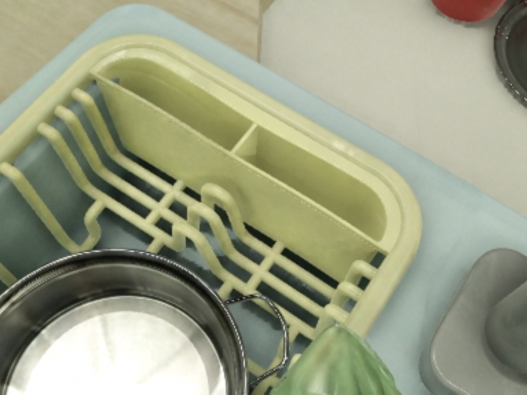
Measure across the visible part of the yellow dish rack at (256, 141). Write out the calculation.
Actual span ≈ 14.3 cm
Edge pixels: (27, 108), (407, 269)
Span in pixels = sqrt((407 - 27)^2 + (269 - 108)^2) = 413 px
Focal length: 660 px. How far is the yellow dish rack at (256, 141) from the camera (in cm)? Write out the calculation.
Depth = focal length * actual span / span in pixels = 660 * 14.3 / 413 = 22.9 cm
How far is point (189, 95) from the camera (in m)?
0.25
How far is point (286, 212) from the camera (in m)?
0.24
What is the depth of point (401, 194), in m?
0.23
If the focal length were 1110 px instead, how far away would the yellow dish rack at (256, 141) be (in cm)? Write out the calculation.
Depth = focal length * actual span / span in pixels = 1110 * 14.3 / 413 = 38.4 cm
